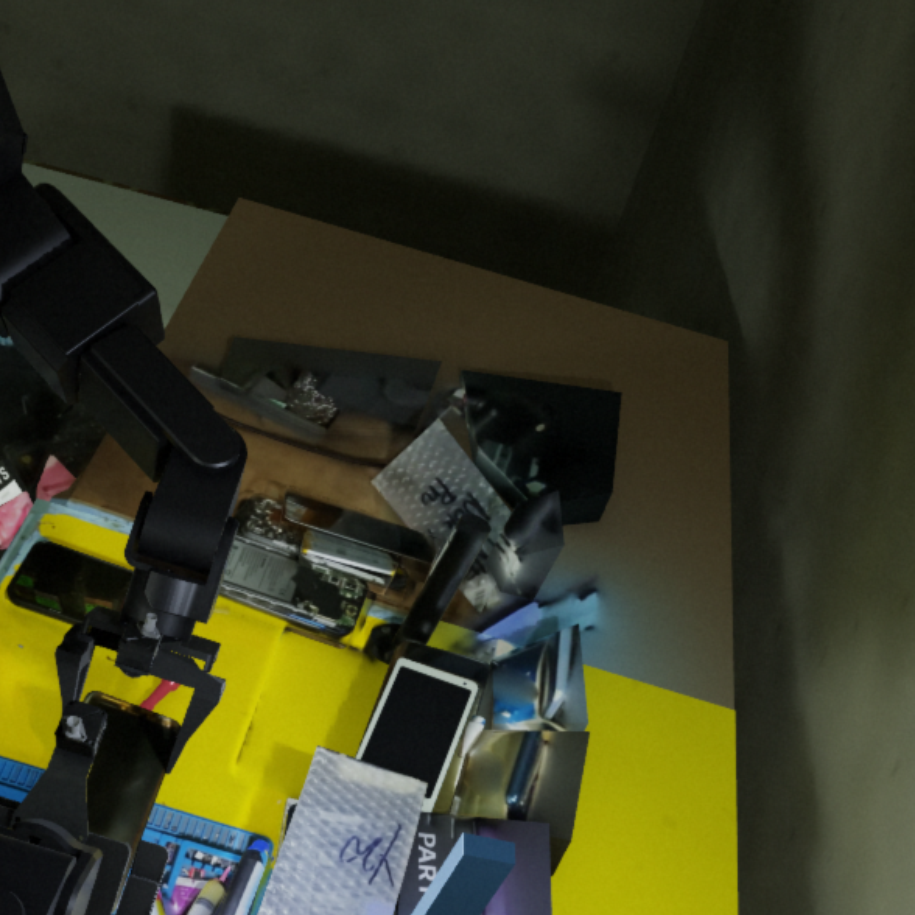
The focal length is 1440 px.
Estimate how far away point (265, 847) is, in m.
1.12
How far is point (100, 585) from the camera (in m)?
1.31
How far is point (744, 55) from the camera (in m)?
2.35
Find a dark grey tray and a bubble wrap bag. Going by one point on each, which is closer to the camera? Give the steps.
Dark grey tray: at (293, 374), depth: about 161.6 cm
Bubble wrap bag: at (322, 864), depth: about 107.0 cm
Depths: 107.0 < 161.6
Answer: bubble wrap bag
